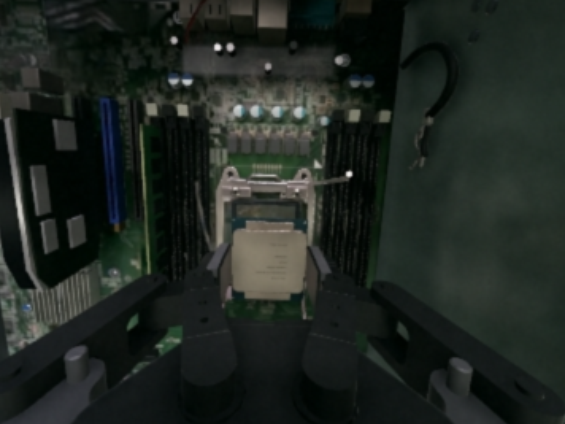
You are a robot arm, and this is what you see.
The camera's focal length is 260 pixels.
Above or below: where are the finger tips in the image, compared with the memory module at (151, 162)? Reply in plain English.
The finger tips appear below the memory module at (151, 162) in the image.
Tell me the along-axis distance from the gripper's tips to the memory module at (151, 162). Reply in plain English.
Depth-wise, along the approach, the memory module at (151, 162) lies in front of the fingers by 1.1 in.
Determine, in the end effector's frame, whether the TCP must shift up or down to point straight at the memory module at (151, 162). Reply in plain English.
To aim directly at the memory module at (151, 162), the end effector must shift, in its own frame, up.
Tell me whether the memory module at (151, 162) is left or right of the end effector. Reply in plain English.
The memory module at (151, 162) is positioned to the gripper's left.
